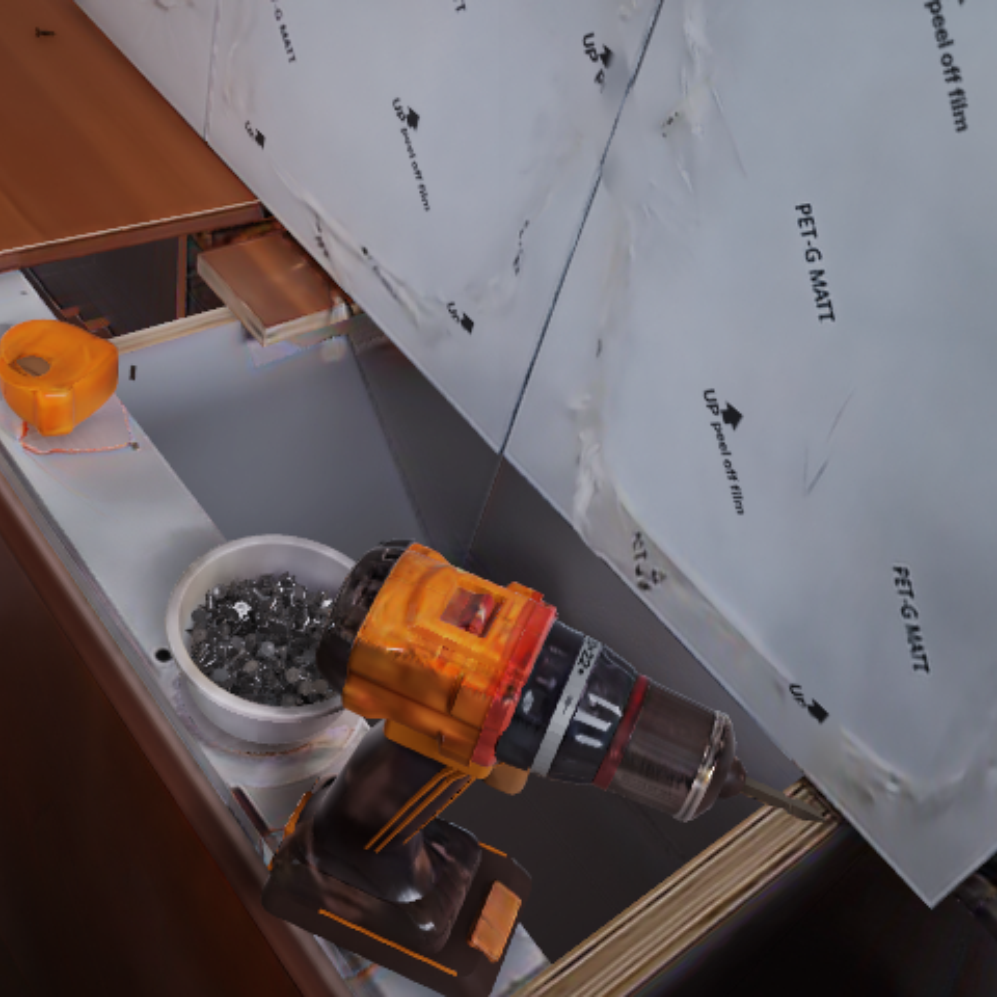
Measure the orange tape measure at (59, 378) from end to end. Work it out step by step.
Real size ≈ 7.3 cm
Endpoints: (0, 378), (118, 378)
Size in pixels = 118 − 0 = 118 px
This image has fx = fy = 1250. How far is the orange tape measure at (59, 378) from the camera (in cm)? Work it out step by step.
Depth = focal length × real size / size in pixels = 1250 × 7.3 / 118 = 77.3 cm
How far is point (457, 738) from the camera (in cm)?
45.5
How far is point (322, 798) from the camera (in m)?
0.571
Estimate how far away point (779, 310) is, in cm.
60.1
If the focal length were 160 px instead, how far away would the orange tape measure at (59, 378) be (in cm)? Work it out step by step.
Depth = focal length × real size / size in pixels = 160 × 7.3 / 118 = 9.9 cm
